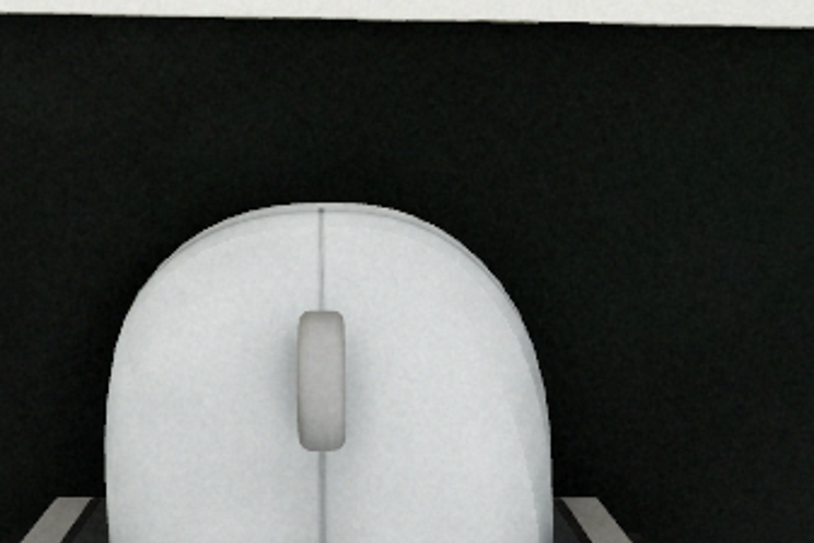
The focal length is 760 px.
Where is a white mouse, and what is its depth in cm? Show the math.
Pixel: (327, 529)
Edge pixels: (106, 470), (550, 470)
Size in pixels = 550 - 106 = 444 px
Physical size ≈ 5.8 cm
Distance from the camera = focal length × physical size / size in pixels = 760 × 5.8 / 444 = 9.9 cm
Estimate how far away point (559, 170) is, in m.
0.117
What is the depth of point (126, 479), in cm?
9.7
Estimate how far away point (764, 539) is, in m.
0.122
